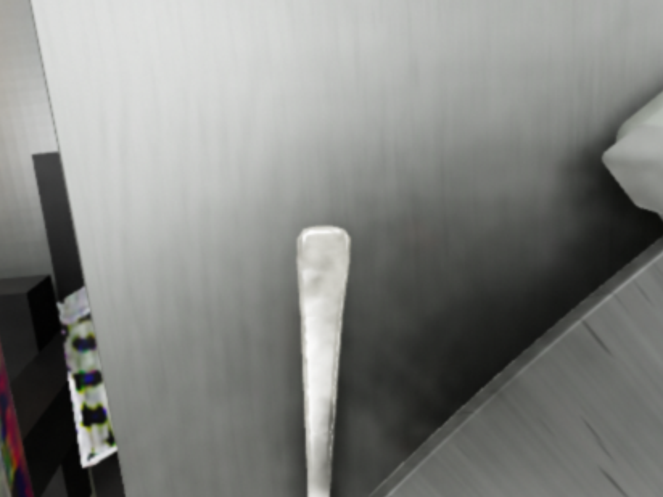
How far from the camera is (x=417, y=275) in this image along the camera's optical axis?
0.681 ft

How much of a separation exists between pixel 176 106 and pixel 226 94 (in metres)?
0.016

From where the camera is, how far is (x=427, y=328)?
0.212 meters

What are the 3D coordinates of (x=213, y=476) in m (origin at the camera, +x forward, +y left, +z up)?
(0.218, 0.042, -0.082)

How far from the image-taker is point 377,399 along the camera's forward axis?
0.710ft

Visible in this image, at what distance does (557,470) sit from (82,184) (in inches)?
6.27

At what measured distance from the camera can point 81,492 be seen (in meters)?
0.900

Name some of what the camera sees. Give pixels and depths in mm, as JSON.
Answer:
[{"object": "silver utensil", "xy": [322, 301], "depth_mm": 204}]

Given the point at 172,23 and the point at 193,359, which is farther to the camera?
the point at 193,359

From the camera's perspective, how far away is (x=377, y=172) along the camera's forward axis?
199mm

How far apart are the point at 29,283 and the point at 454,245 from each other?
0.762 meters

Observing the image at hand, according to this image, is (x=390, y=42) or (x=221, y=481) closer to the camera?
(x=390, y=42)

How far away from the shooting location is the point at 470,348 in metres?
0.215

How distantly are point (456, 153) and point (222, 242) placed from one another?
0.257 feet

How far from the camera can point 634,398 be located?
16.8 cm

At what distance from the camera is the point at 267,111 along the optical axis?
19.1 centimetres

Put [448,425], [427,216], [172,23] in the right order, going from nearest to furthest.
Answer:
[448,425] < [172,23] < [427,216]

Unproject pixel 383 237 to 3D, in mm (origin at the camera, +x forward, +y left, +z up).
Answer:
(204, -16, 4)
